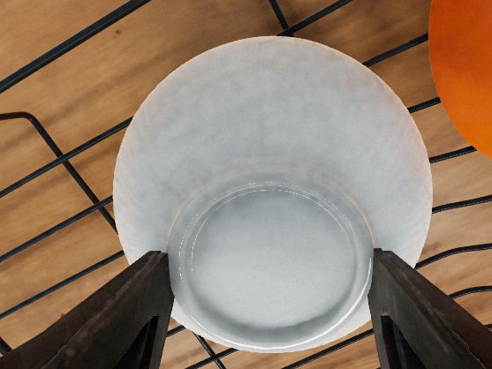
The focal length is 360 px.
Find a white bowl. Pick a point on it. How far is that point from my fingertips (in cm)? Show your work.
Where the fingertips would meet: at (271, 267), depth ~ 9.5 cm
White bowl: at (215, 154), depth ~ 9.0 cm
Forward = object depth - fingertip depth = 9.0 - 9.5 = -0.5 cm
Right of the fingertips ~ -1.4 cm
Down from the fingertips ~ -3.0 cm
Distance = sqrt(forward**2 + right**2 + down**2) = sqrt((-0.5)**2 + (-1.4)**2 + (-3.0)**2) = 3.3 cm
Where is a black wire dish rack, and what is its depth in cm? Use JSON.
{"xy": [120, 12], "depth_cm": 11.4}
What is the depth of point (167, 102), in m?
0.10
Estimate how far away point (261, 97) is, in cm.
9.5
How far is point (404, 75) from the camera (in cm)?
18.1
